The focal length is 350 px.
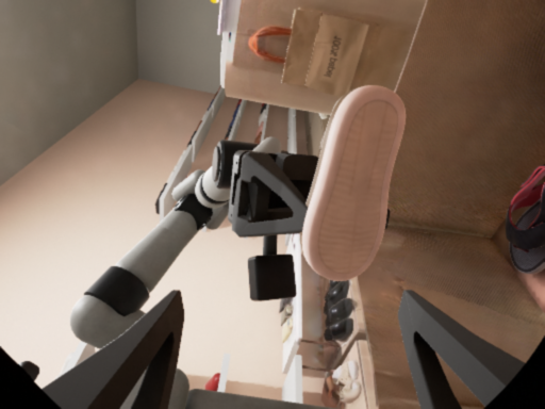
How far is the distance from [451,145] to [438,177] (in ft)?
0.14

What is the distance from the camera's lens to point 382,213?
24.2 cm

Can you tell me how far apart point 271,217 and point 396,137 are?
0.396 ft

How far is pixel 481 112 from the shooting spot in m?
0.39

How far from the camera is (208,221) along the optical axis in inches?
27.45

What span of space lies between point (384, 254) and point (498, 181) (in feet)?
0.56

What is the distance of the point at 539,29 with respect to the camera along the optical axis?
1.102 ft

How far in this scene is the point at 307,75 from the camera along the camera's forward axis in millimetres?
1014

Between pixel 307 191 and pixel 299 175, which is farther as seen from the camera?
pixel 307 191

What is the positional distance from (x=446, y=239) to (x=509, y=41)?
23.9 centimetres

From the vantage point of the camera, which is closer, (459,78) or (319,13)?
(459,78)

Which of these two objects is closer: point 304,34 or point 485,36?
point 485,36

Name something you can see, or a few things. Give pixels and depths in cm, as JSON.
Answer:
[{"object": "white shoe", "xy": [340, 374], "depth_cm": 147.4}, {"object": "sandal", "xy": [340, 256], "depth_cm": 24.0}, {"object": "black shoe", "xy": [346, 305], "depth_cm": 161.3}, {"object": "brown paper bag", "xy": [319, 61], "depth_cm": 98.3}]

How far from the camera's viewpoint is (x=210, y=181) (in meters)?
0.53

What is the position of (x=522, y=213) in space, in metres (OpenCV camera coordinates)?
(0.312, 0.011, 0.441)

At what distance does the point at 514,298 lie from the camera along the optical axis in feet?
1.30

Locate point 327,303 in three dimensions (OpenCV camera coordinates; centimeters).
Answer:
(28.3, 50.7, 181.9)

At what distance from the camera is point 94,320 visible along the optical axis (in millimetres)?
535
